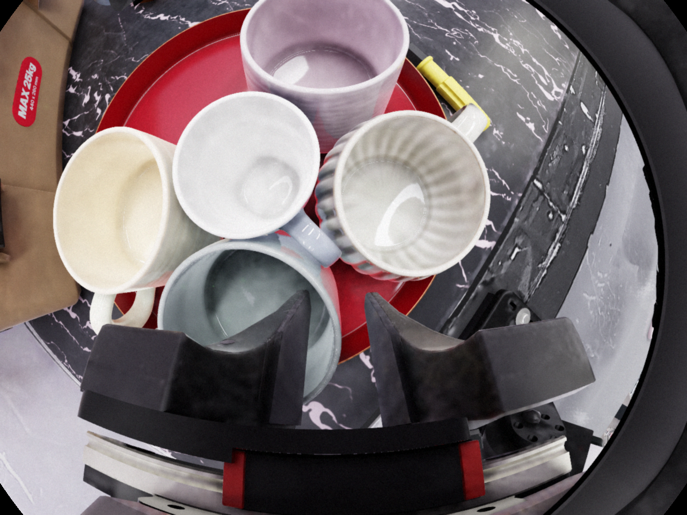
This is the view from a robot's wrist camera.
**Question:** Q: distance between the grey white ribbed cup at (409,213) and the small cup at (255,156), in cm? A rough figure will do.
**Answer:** 12 centimeters.

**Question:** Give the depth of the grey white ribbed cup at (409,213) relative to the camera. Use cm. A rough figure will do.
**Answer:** 21 centimeters.

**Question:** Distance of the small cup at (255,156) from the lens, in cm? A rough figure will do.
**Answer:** 19 centimeters.

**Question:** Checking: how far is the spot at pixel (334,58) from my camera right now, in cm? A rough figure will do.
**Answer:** 19 centimeters.

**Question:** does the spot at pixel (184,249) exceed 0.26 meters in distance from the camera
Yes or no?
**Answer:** No.

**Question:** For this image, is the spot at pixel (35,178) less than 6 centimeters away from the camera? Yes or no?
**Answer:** No.

